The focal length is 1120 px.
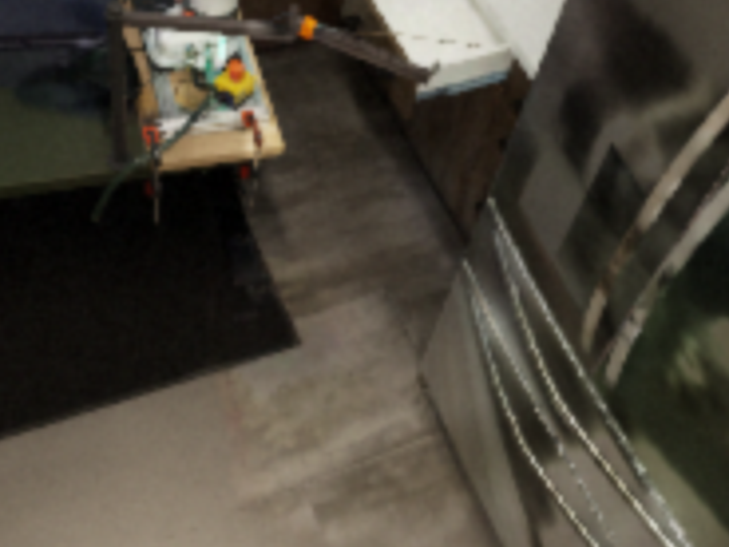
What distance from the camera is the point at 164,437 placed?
2936mm

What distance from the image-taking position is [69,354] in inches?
118.71

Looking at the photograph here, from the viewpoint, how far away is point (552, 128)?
2.043 meters

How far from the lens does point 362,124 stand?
358.8cm

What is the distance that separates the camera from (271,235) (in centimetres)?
331.2

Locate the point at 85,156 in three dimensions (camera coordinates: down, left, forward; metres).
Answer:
(-0.266, 0.631, 2.518)

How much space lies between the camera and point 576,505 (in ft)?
7.847

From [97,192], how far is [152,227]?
207 millimetres

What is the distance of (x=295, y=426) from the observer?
3.004 m

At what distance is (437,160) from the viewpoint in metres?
3.308

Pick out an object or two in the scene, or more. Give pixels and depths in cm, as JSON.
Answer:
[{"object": "fridge drawer", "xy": [627, 501], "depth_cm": 212.2}, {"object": "fridge door", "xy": [707, 61], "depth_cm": 158.1}]

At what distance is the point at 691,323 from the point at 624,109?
361mm

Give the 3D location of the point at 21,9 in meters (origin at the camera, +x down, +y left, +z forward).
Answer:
(-0.593, 0.770, 2.474)
